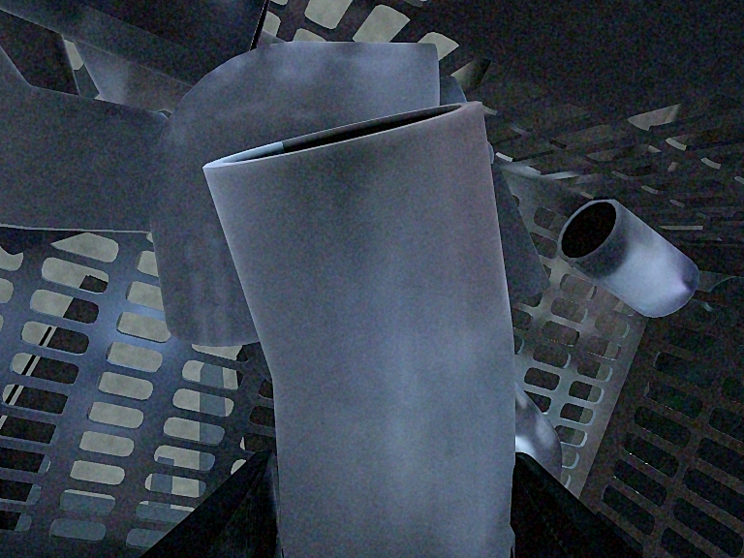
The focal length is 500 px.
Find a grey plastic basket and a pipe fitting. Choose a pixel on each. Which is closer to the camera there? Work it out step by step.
Grey plastic basket: at (539, 37), depth ≈ 14.7 cm
Pipe fitting: at (416, 413), depth ≈ 7.1 cm
Comparison: 7.1 < 14.7
Closer to the camera: pipe fitting
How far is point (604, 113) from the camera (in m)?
0.181
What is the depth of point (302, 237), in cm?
6.3
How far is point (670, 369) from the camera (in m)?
0.620
